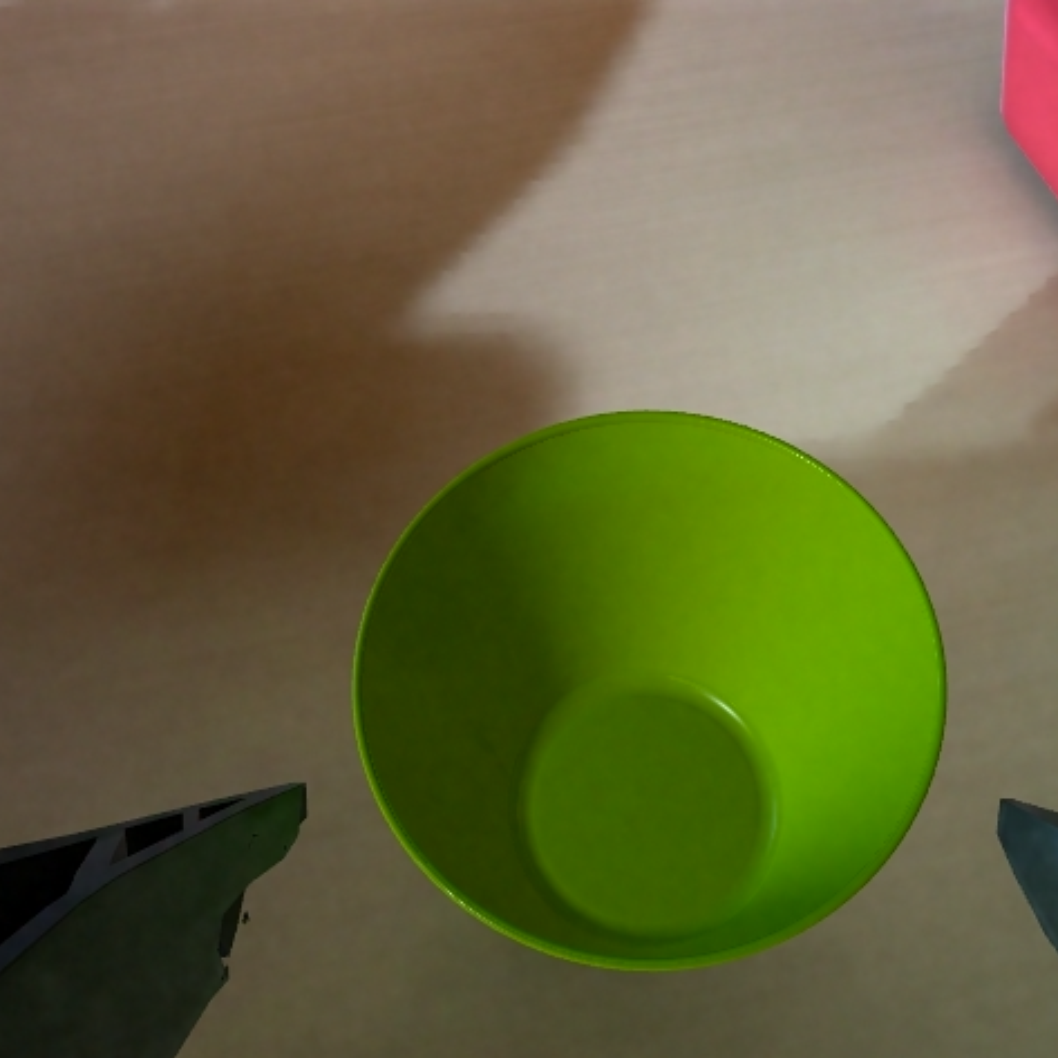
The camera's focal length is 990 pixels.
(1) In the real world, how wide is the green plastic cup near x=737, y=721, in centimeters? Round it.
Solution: About 8 centimeters, judging by the image.
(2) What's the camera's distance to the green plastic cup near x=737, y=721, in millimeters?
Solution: Estimated at 206 millimeters.
